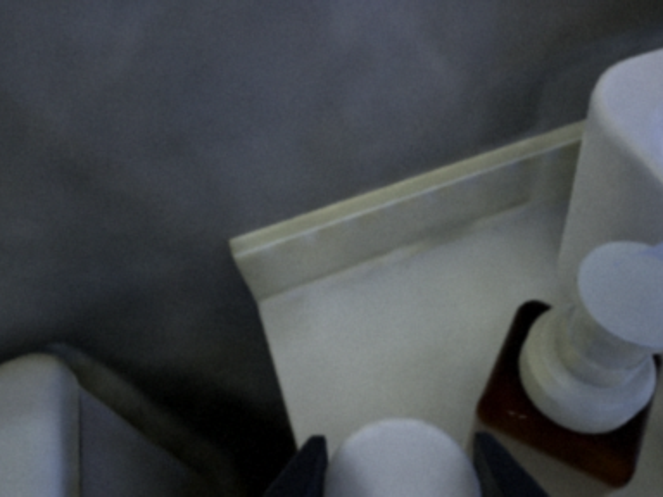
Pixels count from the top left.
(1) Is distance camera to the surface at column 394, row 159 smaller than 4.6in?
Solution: No
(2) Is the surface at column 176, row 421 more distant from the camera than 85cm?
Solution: No
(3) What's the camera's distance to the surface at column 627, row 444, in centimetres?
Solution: About 17.8cm
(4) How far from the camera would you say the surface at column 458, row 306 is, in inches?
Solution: About 12.9in
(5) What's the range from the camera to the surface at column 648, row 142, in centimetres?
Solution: About 20.4cm
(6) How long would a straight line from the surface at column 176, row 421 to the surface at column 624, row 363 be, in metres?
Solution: About 0.408m
